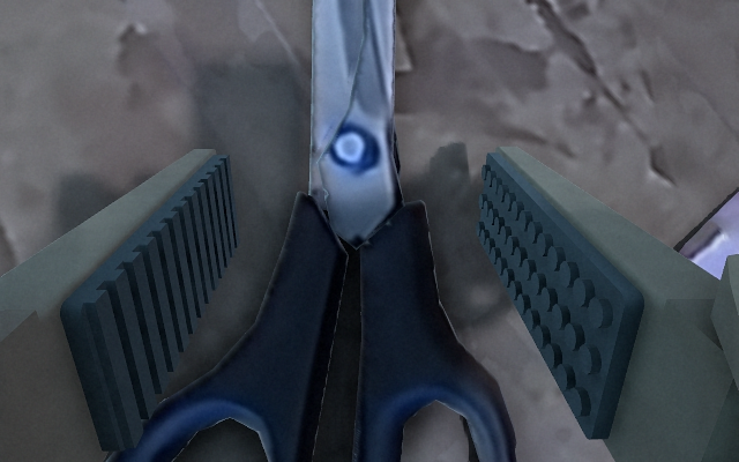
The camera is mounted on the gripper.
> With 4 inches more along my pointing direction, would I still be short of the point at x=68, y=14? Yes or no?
No.
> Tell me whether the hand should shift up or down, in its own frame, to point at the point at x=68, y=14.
Up.
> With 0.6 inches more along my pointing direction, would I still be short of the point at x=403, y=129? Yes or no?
Yes.
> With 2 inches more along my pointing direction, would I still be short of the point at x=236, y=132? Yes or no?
No.
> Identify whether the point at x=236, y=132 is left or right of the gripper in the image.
Left.
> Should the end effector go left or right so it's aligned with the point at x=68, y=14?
Left.
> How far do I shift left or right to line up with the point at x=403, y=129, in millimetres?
Right 12 millimetres.
